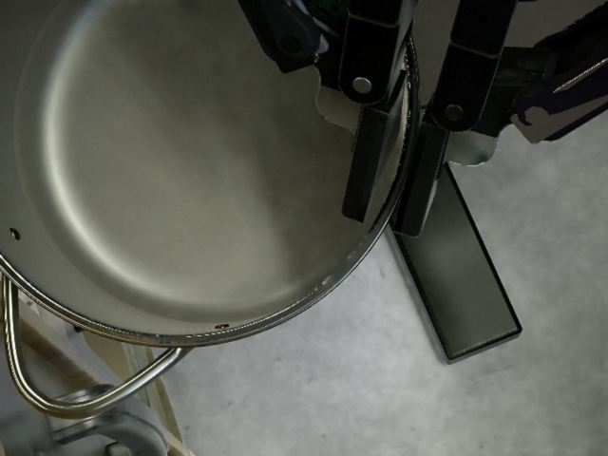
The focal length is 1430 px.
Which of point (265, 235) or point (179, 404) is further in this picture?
point (179, 404)

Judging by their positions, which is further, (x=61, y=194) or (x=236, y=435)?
(x=236, y=435)

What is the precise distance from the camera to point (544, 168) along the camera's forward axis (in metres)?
1.26

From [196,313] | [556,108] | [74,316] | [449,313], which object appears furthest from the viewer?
[449,313]

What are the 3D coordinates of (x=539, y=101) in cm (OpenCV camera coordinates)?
(5.3, -2.9, 32.4)

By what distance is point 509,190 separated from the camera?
125.6 centimetres

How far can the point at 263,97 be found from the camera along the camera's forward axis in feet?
1.43

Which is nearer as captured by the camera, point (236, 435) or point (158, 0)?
point (158, 0)

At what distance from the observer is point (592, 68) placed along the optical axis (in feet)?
1.03

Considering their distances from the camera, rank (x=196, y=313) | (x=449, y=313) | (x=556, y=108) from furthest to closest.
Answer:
(x=449, y=313), (x=196, y=313), (x=556, y=108)

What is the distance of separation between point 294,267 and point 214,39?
7.5 centimetres

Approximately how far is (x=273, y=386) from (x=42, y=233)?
809 millimetres

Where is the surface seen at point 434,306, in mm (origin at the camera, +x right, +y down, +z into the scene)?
(109, 66, 1195)

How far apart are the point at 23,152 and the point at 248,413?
80.2 cm

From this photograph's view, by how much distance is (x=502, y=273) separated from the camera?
1.24 m

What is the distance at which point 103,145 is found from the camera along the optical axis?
17.34 inches

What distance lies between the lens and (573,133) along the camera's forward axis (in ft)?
4.16

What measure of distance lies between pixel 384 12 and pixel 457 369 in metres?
0.92

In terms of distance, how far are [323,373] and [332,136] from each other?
2.633 feet

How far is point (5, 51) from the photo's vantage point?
41.4cm

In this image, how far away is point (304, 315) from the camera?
123.5 cm

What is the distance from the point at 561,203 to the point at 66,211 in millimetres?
866

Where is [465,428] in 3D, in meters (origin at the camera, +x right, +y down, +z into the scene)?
(0.136, 0.169, 1.202)
